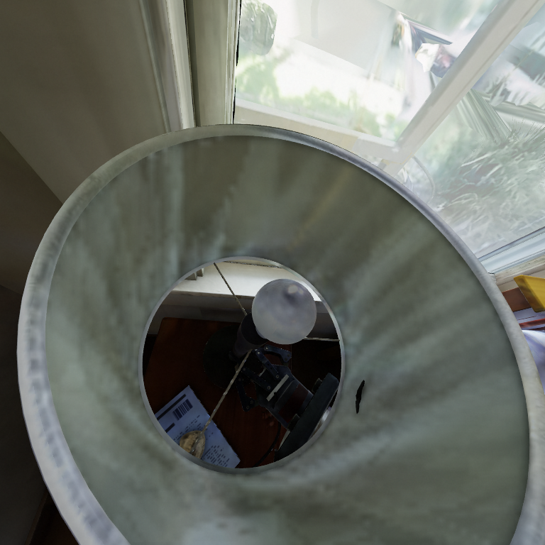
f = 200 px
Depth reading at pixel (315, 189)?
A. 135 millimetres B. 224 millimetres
B
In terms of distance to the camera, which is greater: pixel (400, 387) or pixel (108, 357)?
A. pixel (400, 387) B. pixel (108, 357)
A
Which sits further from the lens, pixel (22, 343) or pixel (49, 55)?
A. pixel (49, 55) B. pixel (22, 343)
A
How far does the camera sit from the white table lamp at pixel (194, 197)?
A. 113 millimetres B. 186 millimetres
B
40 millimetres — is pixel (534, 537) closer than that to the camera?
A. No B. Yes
A
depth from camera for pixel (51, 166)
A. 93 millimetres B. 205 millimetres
B
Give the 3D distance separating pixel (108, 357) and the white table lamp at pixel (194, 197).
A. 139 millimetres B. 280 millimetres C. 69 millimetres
A
